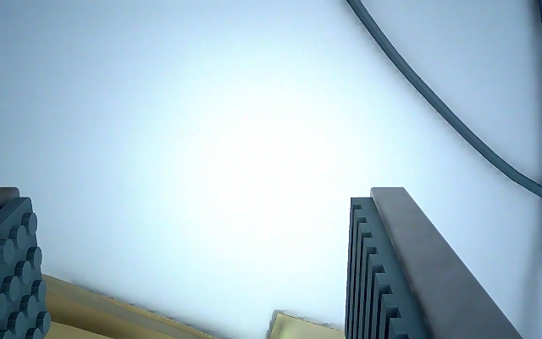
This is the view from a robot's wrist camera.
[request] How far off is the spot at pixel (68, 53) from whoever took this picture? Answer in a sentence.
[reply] Seen from the camera, the spot at pixel (68, 53) lies at a depth of 179 mm.
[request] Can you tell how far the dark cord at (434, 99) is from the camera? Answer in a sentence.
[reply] The dark cord at (434, 99) sits 176 mm from the camera.
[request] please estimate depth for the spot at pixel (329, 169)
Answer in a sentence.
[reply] In this image, the depth of the spot at pixel (329, 169) is roughly 185 mm.
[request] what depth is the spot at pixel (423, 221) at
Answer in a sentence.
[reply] Measured from the camera, the spot at pixel (423, 221) is 75 mm away.
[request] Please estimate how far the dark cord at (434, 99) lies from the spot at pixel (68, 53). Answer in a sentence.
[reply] A string stretched from the dark cord at (434, 99) to the spot at pixel (68, 53) would measure 106 mm.
